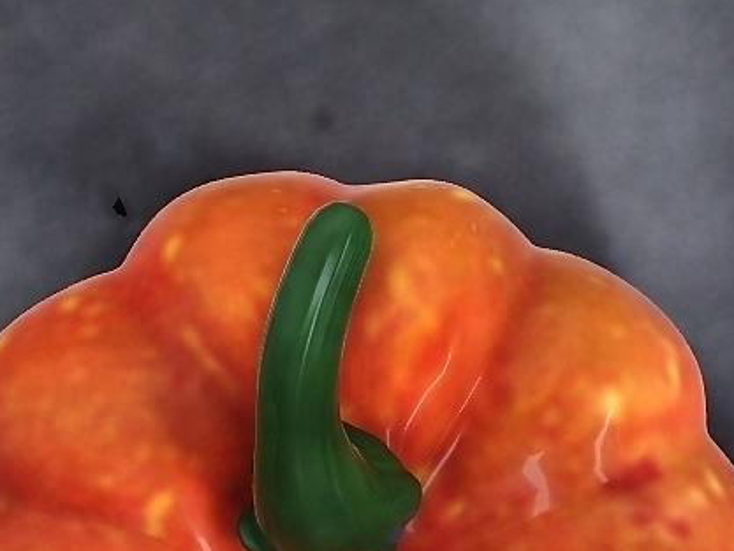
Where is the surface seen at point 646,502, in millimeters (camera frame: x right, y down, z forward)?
(22, 18, 76)

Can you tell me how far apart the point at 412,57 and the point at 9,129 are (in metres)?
0.052

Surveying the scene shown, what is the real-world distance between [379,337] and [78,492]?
0.085 ft

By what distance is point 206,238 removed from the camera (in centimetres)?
8.1

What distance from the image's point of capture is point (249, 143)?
0.129 m

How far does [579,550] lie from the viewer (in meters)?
0.075

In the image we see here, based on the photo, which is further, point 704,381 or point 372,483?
point 704,381

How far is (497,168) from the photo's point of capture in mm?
128

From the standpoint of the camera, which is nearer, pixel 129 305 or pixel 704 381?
pixel 129 305

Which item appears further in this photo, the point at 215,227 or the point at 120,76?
the point at 120,76

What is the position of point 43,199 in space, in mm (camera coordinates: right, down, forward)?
(-41, -10, 129)

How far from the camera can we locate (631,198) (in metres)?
0.128

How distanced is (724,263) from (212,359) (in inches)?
3.00

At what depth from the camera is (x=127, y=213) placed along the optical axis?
0.128 m

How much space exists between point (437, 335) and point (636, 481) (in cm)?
2.0

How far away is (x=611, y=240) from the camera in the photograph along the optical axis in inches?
5.02

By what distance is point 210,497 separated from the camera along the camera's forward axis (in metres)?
0.075

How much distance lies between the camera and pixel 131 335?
81 millimetres

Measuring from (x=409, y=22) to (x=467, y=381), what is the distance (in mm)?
67

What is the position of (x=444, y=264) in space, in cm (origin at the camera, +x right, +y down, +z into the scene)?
(0.6, -0.1, 7.8)
